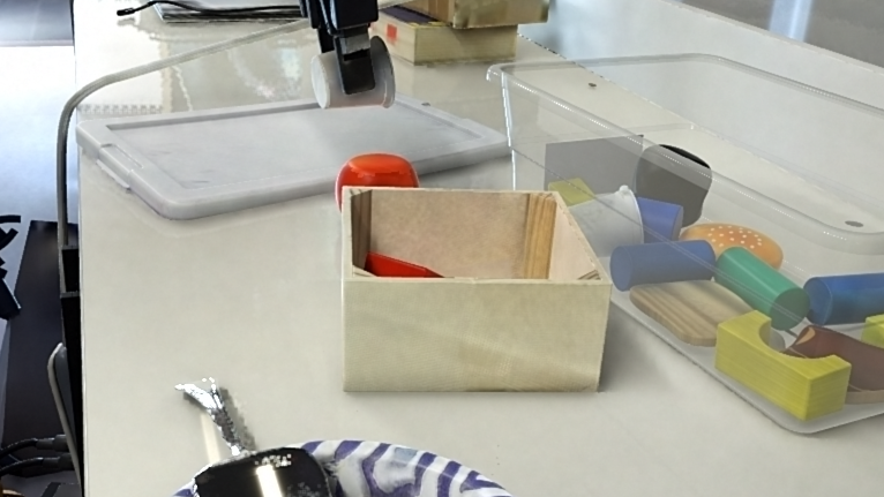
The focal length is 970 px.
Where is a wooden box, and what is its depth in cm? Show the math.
Position in the image: (548, 302)
Edges: (341, 288), (611, 288)
Size in pixels = 611 - 341 = 270 px
Physical size ≈ 13.2 cm
Depth = focal length × physical size / size in pixels = 970 × 13.2 / 270 = 47.4 cm
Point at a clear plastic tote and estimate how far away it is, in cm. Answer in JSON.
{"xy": [772, 277], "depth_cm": 45.7}
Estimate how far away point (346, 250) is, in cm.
49.5
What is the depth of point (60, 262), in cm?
97.8
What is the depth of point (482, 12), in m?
1.16
